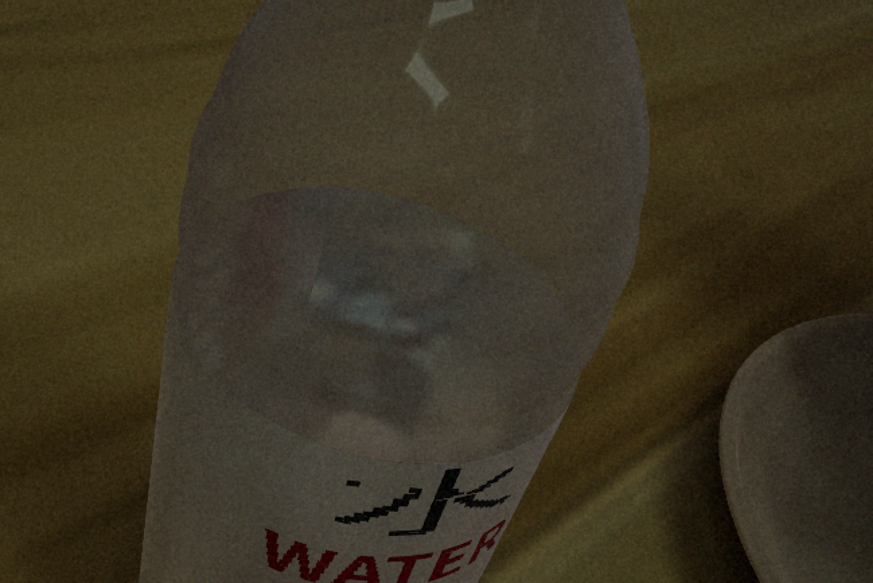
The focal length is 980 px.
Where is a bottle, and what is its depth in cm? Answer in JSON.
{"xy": [480, 150], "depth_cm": 9.8}
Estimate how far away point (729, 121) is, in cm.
44.0
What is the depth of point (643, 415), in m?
0.280
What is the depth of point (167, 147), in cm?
32.7
